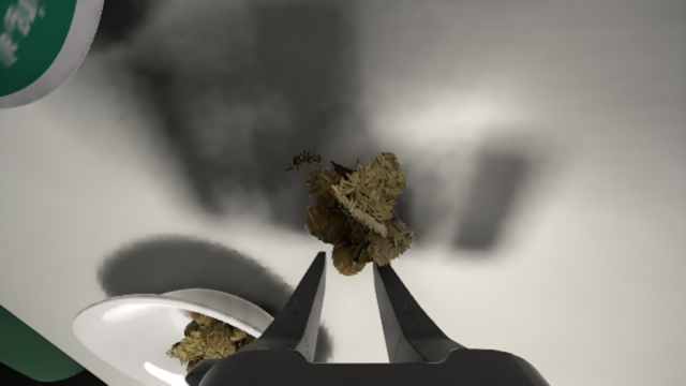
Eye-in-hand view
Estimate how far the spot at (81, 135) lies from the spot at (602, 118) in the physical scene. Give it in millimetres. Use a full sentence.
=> The spot at (602, 118) and the spot at (81, 135) are 258 millimetres apart.
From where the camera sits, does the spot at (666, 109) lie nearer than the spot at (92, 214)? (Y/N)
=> Y.
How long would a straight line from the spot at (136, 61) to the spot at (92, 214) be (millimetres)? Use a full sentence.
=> In the real scene, the spot at (136, 61) and the spot at (92, 214) are separated by 132 millimetres, point to point.
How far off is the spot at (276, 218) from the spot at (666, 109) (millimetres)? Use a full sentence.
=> The distance separating the spot at (666, 109) and the spot at (276, 218) is roughly 183 millimetres.
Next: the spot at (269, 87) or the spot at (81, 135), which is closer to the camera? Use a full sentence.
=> Of the spot at (269, 87) and the spot at (81, 135), the lower depth value goes to the spot at (269, 87).
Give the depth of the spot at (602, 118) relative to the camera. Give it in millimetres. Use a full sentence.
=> The spot at (602, 118) is at a depth of 95 millimetres.
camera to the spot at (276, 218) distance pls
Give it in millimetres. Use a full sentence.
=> From where the picture was taken, the spot at (276, 218) is about 148 millimetres away.
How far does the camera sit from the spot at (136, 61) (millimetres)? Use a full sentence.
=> The depth at the spot at (136, 61) is 109 millimetres.
